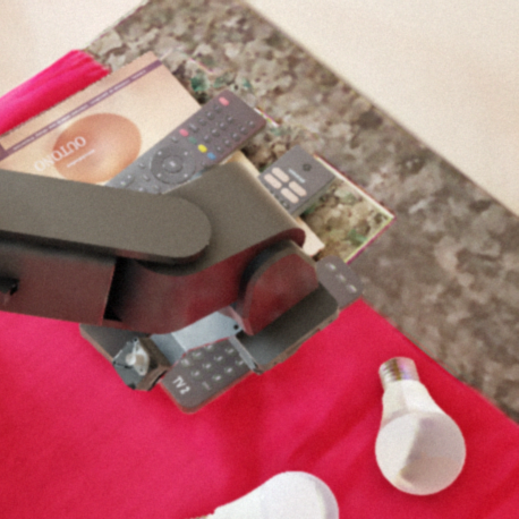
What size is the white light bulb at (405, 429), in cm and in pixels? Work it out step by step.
True size ≈ 8.0 cm
Edge pixels: (383, 396), (445, 487)
Size in pixels = √((445 − 383)² + (487 − 396)²) = 110 px
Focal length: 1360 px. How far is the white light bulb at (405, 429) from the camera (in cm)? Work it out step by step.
Distance from the camera = focal length × true size / size in pixels = 1360 × 8.0 / 110 = 98.9 cm
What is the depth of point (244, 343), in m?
0.867
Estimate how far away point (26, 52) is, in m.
1.627
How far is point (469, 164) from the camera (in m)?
1.053
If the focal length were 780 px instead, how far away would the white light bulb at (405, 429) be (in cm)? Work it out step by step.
Distance from the camera = focal length × true size / size in pixels = 780 × 8.0 / 110 = 56.7 cm
